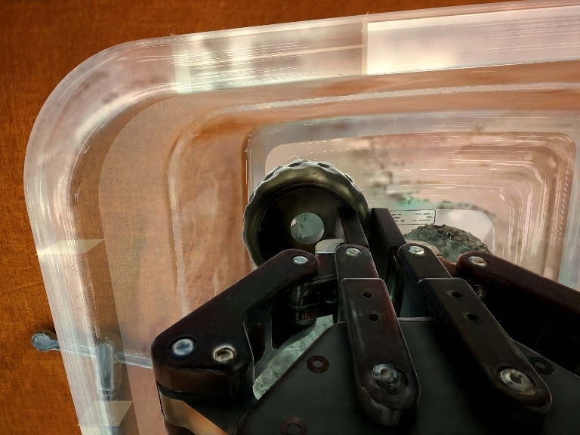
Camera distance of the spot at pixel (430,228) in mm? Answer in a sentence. As far as I can tell, the spot at pixel (430,228) is 209 mm from the camera.
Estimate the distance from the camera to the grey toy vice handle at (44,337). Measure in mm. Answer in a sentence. The depth of the grey toy vice handle at (44,337) is 282 mm.
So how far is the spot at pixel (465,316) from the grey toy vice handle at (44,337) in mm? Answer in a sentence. The vector from the spot at pixel (465,316) to the grey toy vice handle at (44,337) has a length of 301 mm.
